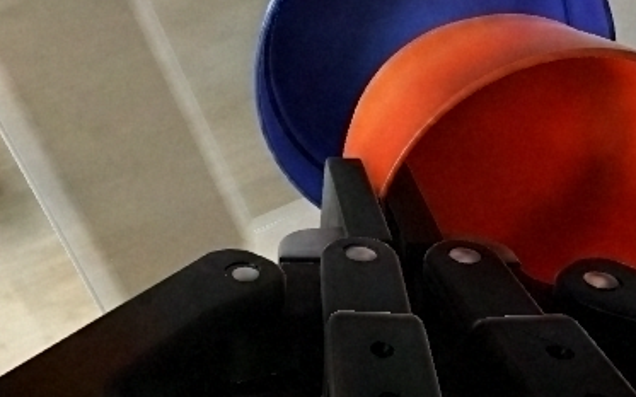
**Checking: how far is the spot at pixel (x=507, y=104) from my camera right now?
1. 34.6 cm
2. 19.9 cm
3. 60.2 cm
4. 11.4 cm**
2

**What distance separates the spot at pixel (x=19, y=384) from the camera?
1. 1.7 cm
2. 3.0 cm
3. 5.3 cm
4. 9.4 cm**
4

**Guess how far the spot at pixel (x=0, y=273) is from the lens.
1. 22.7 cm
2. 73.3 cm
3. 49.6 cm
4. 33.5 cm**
4

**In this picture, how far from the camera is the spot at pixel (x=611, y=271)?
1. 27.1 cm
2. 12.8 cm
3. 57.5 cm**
2

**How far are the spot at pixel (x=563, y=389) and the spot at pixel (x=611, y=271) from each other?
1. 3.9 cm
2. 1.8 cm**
1

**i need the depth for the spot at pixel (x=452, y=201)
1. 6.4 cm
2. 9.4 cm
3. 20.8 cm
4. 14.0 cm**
3

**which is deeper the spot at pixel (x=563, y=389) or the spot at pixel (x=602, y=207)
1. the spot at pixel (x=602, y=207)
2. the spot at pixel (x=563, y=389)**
1

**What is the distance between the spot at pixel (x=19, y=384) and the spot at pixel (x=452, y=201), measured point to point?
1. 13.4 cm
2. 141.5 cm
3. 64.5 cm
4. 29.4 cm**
1

